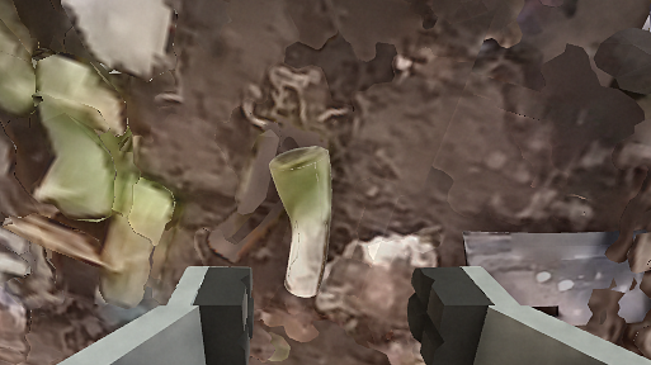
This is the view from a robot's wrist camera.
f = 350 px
Lining my fingers up with the spot at pixel 486,245 takes a sideways move of 0.06 metres to the right.
Seen from the wrist camera, the spot at pixel 527,284 is offset from the fingertips by 0.07 metres to the right.
Projected onto the approach axis, the distance from the fingertips to the cut garlic stalk comes to 0.03 metres.
In my own camera frame, to point at the cut garlic stalk I have to go up.
The forward distance from the fingertips along the tool axis to the spot at pixel 527,284 is 0.03 metres.
